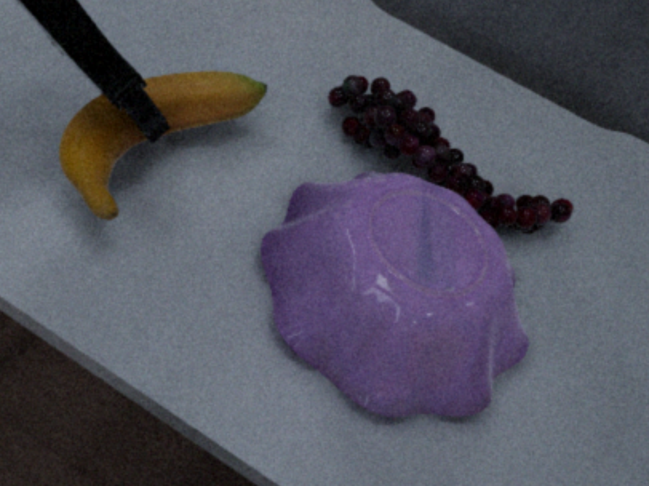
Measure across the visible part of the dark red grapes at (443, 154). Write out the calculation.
Actual size ≈ 23.2 cm
Edges: (335, 87), (549, 220)
Size in the image = sqrt((549 - 335)^2 + (220 - 87)^2) = 252 px
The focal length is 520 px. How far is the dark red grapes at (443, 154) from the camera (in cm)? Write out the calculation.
Depth = focal length * actual size / size in the image = 520 * 23.2 / 252 = 47.9 cm
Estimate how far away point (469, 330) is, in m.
0.341
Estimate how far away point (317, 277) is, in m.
0.357
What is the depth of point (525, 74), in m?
0.684
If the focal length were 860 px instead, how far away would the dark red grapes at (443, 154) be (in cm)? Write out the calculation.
Depth = focal length * actual size / size in the image = 860 * 23.2 / 252 = 79.2 cm
